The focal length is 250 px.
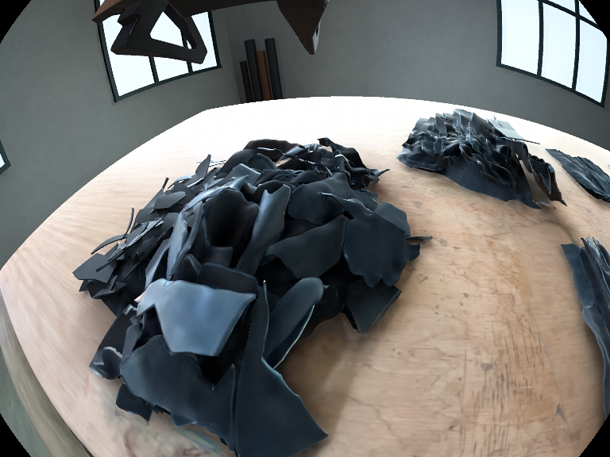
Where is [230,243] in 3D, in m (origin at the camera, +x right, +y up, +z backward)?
(-0.049, -0.010, -0.157)

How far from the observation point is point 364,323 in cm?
13.8

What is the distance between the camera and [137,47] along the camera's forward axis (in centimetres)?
9.5

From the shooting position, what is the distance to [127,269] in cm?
17.6

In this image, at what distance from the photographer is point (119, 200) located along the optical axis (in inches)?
13.34

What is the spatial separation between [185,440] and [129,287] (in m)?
0.125

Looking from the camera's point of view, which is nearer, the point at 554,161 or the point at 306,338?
the point at 306,338

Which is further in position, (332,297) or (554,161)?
(554,161)

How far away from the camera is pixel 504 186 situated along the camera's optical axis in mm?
230

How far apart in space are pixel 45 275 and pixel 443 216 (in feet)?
1.694

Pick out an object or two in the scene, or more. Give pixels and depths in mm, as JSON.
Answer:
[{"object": "broad jagged scrap", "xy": [389, 251], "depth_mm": 176}, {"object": "dark pointed scrap", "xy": [272, 411], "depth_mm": 94}, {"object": "blue-grey scrap", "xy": [183, 321], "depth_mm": 108}]

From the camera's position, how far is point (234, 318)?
0.349ft

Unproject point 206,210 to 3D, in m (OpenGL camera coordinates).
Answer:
(-0.065, 0.012, -0.152)

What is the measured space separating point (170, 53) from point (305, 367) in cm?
22.3

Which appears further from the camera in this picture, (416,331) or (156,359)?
(416,331)

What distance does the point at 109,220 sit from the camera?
0.951 feet

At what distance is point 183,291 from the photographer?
0.116 meters
